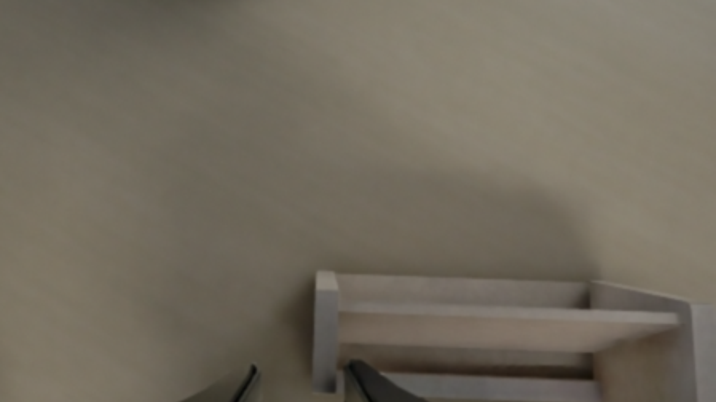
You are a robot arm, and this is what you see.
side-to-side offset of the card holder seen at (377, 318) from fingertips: From here, 20mm right.
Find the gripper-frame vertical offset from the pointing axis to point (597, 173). In the gripper's frame, the vertical correction needed to align with point (597, 173) is 45mm up.
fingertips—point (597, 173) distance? Approximately 139mm.
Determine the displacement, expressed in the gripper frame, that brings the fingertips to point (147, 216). To get to point (147, 216): 60mm left, 30mm up and 68mm forward.
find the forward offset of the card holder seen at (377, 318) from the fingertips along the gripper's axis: 6mm or so.
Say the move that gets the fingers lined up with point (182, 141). I'd say 47mm left and 56mm up.
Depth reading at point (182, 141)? Roughly 223mm from the viewpoint.
